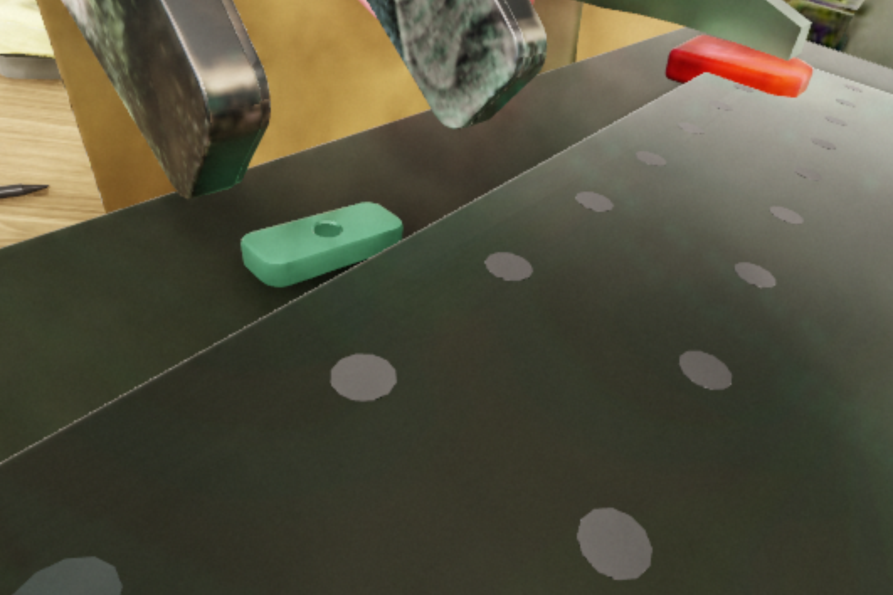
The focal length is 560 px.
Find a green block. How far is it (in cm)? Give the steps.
Position in the image: (327, 251)
Opposite edges: (244, 265), (401, 223)
Span in pixels = √((401 - 244)² + (265 - 223)²) = 163 px
Real span ≈ 2.3 cm
Depth = focal length · real span / span in pixels = 560 · 2.3 / 163 = 7.9 cm
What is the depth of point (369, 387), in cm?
5.0
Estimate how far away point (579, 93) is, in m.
0.165
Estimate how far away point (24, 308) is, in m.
0.066
